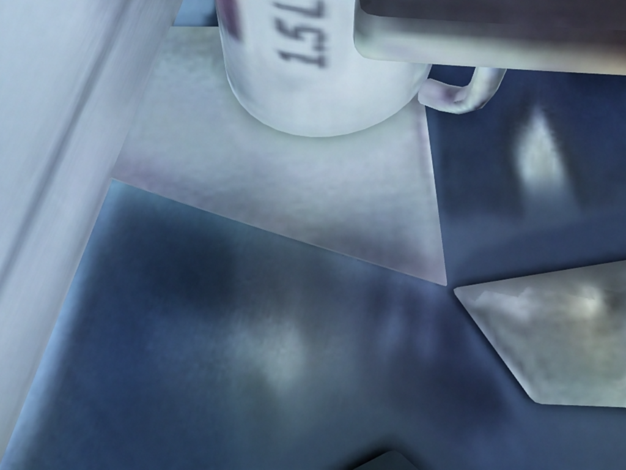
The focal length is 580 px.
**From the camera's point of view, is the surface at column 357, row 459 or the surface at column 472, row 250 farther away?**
surface at column 472, row 250

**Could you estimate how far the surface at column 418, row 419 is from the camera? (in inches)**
9.4

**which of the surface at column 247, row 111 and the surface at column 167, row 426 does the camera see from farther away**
surface at column 247, row 111

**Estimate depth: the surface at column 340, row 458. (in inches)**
9.1

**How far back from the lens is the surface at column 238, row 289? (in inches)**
10.3

